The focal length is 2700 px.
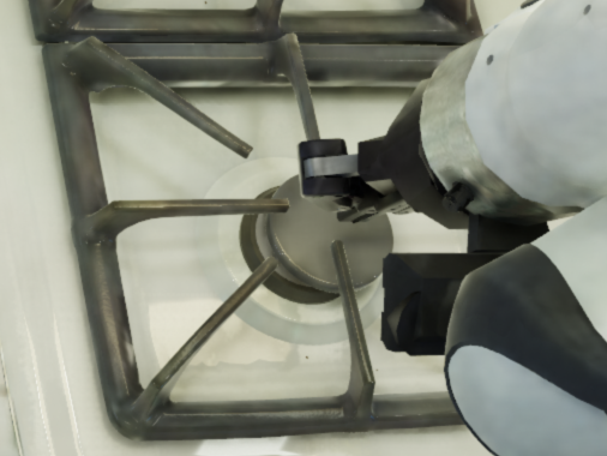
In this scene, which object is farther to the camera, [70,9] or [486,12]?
[486,12]

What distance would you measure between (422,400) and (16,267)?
0.730 ft

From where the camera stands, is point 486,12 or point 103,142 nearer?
point 103,142

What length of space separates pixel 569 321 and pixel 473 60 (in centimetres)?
16.8

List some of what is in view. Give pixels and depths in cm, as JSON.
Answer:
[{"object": "burner grate", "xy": [140, 406], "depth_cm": 133.8}]

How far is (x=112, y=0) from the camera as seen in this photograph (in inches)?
58.69

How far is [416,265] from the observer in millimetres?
1195

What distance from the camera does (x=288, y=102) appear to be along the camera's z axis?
58.96 inches

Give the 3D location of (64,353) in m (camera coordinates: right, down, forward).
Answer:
(-0.121, 0.063, 1.359)

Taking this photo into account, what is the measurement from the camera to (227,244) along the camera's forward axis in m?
1.432

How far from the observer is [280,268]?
142.8 cm

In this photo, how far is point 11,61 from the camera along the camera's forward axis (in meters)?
1.431

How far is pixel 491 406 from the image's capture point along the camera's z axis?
108.6cm

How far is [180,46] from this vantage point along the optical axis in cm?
146.0

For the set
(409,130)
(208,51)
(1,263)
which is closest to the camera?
(409,130)

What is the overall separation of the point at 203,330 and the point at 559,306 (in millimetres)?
326

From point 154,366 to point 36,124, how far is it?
0.144 m

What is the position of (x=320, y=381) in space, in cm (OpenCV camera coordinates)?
(0.9, 8.0, 141.5)
